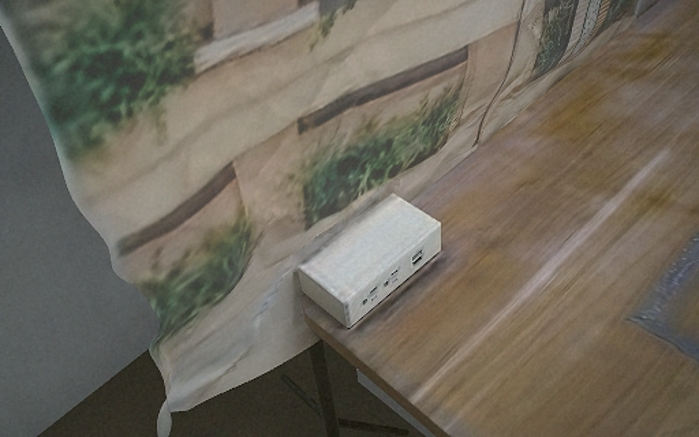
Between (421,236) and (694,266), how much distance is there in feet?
0.932

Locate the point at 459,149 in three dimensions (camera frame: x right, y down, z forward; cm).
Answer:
(13.2, -8.3, 81.4)

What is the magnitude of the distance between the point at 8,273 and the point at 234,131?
1002mm

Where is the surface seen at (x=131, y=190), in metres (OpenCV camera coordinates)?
(-0.146, -0.019, 0.451)

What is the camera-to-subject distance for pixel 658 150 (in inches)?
32.17

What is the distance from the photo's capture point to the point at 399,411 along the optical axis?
0.654m

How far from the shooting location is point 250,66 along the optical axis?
488 millimetres

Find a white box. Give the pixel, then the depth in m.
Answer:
[397, 241], 0.683 m

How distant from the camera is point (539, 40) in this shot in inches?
30.78

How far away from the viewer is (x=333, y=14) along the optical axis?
0.528 metres

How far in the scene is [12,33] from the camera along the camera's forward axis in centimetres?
34.5

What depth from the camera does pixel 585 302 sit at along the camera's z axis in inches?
26.54

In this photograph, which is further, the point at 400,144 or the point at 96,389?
the point at 96,389

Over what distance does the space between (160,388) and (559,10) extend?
4.180 ft

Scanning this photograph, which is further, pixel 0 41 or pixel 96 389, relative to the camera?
pixel 96 389

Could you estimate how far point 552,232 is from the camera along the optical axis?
740mm

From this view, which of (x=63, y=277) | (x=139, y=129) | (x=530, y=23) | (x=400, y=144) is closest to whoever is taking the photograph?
(x=139, y=129)

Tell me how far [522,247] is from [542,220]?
0.048m
